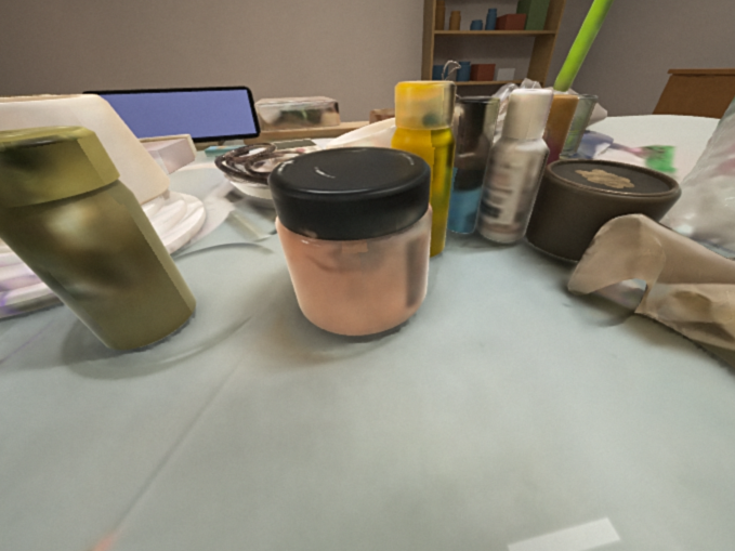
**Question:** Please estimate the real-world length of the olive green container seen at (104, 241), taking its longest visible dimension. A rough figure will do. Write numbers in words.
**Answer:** seven centimetres

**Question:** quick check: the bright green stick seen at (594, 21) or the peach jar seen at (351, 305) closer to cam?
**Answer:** the peach jar

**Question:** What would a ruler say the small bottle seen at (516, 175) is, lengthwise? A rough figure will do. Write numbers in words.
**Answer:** seven centimetres

